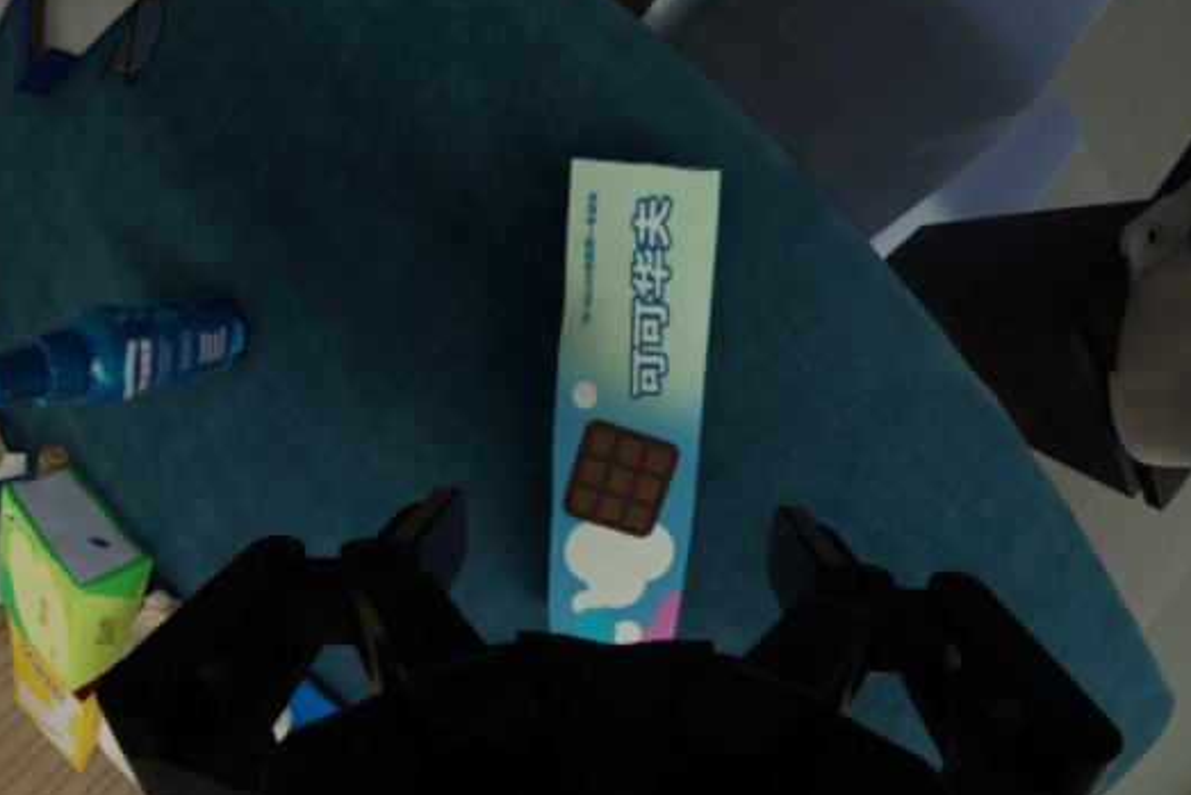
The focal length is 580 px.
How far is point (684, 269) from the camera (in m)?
0.202
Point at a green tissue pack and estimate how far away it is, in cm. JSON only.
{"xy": [51, 527], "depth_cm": 21.3}
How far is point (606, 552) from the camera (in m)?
0.214
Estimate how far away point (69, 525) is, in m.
0.228
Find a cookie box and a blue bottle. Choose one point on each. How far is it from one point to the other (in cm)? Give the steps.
Cookie box: pixel (650, 490), depth ≈ 21.1 cm
Blue bottle: pixel (192, 329), depth ≈ 21.0 cm
Gap in the image plane ≈ 21.7 cm
Depth gap = 21.1 - 21.0 = 0.1 cm
Total distance = √(gap in the image plane² + depth gap²) = √(21.7² + 0.1²) = 21.7 cm
